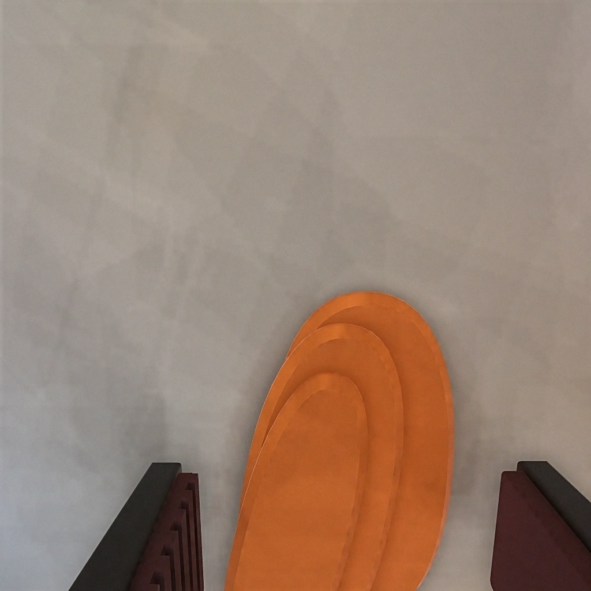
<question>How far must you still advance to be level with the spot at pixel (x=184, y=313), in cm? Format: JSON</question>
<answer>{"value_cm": 1.2}</answer>
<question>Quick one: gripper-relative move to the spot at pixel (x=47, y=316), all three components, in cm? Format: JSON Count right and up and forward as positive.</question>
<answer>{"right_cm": -5.1, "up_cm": 3.2, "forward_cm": 1.2}</answer>
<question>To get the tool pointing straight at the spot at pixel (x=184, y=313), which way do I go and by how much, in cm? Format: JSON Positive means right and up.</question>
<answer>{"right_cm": -2.7, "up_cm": 3.3}</answer>
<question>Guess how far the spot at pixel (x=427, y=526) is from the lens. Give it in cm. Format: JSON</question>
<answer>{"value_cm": 8.3}</answer>
